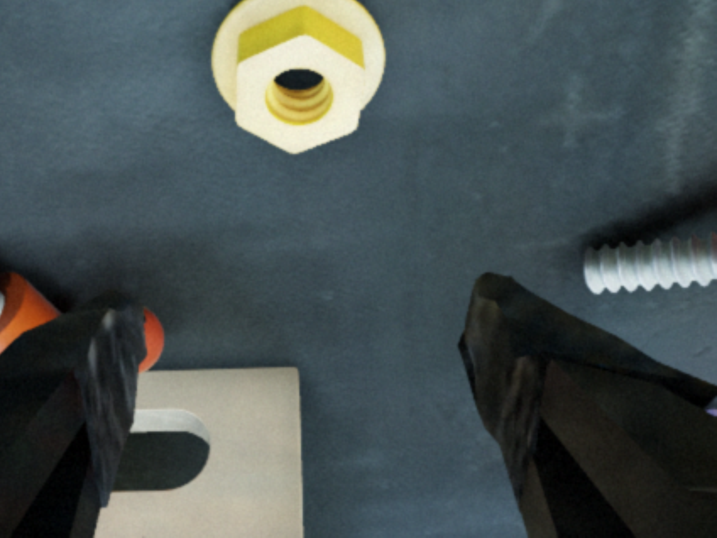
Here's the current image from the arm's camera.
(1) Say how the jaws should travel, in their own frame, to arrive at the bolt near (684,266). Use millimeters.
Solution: 90 millimetres right / 17 millimetres down / 48 millimetres forward
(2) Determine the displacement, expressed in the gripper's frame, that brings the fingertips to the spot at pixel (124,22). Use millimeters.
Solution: 34 millimetres left / 38 millimetres up / 44 millimetres forward
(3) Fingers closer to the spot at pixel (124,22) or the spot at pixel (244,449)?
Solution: The spot at pixel (124,22)
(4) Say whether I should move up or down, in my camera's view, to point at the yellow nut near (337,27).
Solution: Up
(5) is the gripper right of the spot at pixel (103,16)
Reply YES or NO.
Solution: YES
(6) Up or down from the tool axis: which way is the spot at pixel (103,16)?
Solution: Up
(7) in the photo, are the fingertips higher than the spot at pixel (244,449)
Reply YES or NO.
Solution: YES
